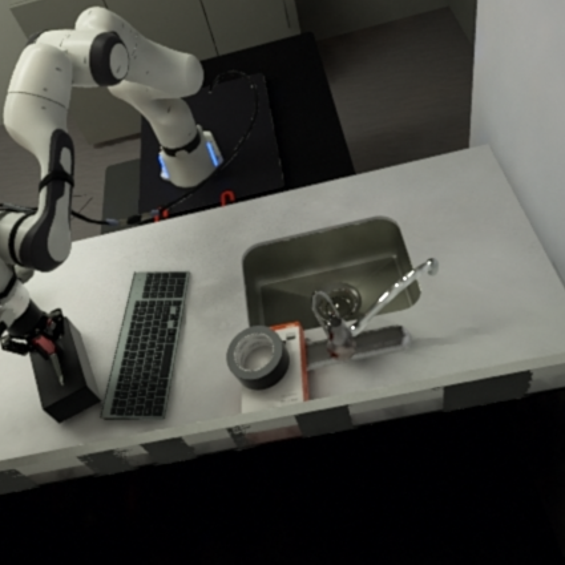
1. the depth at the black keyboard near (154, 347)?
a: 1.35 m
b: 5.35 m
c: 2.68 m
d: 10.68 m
a: 1.35 m
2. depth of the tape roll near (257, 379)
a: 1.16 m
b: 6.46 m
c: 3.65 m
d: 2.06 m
a: 1.16 m
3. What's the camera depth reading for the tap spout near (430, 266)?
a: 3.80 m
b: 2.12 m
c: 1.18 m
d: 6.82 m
c: 1.18 m
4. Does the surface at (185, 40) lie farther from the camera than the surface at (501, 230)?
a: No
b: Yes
b: Yes
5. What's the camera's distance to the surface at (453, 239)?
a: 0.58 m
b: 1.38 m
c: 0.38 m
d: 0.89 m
b: 1.38 m
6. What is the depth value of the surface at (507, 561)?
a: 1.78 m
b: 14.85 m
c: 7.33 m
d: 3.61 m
a: 1.78 m
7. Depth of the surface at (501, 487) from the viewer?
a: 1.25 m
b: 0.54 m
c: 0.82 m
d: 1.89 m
d: 1.89 m
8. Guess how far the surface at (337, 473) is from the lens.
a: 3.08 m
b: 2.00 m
b: 2.00 m
